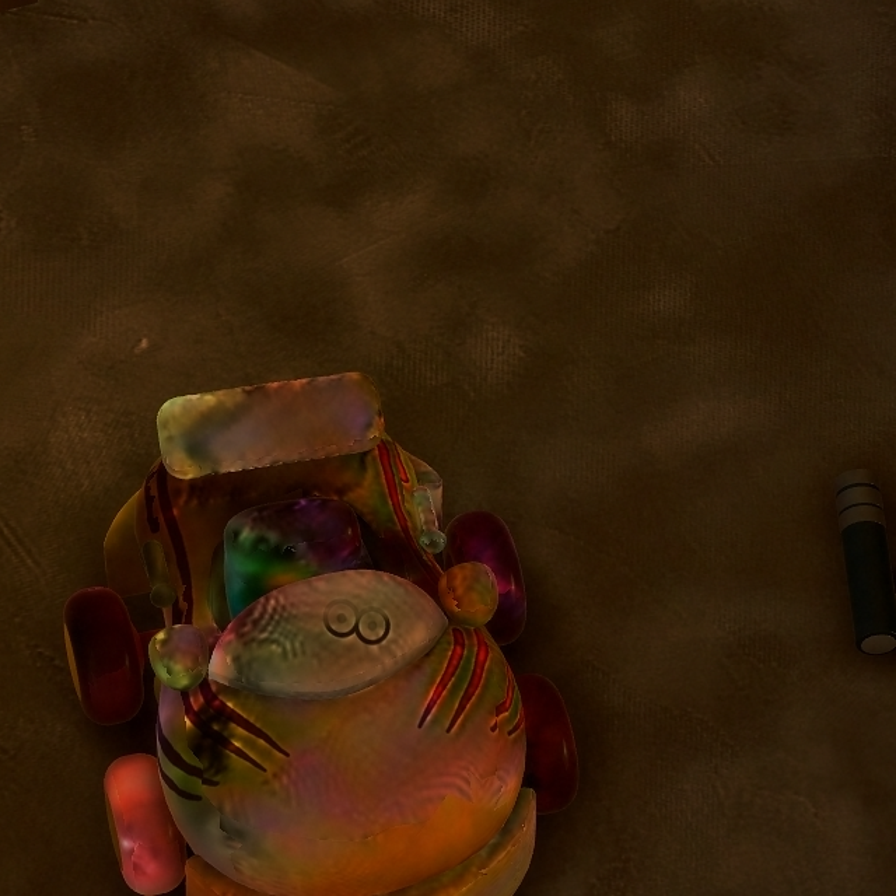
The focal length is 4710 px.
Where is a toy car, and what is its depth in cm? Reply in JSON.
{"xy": [345, 626], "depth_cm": 96.8}
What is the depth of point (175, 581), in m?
1.00
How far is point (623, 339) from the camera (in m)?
1.09
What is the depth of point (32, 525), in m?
1.07
